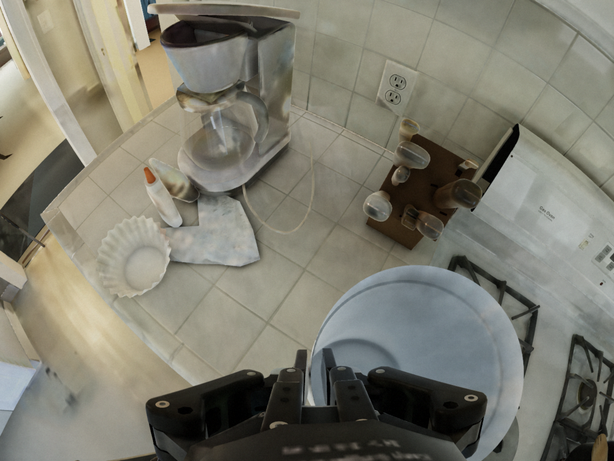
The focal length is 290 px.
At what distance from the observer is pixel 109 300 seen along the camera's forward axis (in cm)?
42.3

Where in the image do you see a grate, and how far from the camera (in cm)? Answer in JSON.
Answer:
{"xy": [458, 258], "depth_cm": 53.5}

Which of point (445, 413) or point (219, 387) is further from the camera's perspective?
point (219, 387)

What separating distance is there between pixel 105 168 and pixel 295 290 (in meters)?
0.530

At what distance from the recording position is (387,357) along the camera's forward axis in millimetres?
335

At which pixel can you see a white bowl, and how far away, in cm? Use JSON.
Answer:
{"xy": [131, 236], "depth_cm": 45.7}

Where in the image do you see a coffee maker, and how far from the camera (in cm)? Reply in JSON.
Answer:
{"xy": [264, 55], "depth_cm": 36.1}

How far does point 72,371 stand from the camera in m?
1.046

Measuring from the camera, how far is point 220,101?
1.296 feet

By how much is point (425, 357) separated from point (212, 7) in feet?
1.468

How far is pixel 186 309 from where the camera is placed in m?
0.436

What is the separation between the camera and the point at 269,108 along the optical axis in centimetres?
46.3

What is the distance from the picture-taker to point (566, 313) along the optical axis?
19.08 inches

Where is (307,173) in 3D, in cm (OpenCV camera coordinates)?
(0.1, -11.8, 59.1)

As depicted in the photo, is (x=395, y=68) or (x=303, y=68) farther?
(x=303, y=68)

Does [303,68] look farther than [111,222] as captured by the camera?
Yes

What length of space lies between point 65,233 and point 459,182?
706 mm

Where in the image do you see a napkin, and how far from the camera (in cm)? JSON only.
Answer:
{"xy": [222, 240], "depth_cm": 49.0}

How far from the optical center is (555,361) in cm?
42.9

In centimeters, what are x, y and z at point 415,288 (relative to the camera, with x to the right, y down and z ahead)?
(8.0, 4.3, 20.0)

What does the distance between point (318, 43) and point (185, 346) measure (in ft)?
2.059
